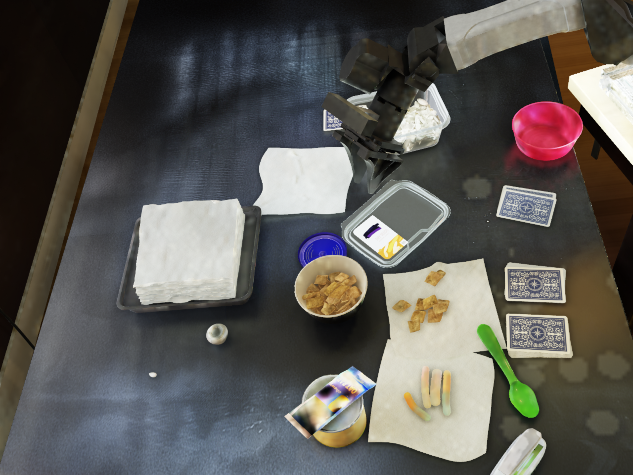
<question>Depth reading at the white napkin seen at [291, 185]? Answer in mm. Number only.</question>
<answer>1240</answer>
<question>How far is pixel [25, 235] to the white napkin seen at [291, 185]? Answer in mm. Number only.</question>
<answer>1199</answer>
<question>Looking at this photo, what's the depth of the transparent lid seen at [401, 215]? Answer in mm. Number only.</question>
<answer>1151</answer>
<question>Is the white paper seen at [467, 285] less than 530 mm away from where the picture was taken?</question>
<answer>No</answer>
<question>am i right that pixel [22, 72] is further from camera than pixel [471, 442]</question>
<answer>Yes</answer>
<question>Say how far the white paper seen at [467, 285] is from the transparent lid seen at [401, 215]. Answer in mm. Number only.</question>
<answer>180</answer>
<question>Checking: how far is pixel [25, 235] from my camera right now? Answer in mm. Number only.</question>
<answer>2066</answer>
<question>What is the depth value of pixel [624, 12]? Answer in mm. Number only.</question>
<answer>883</answer>
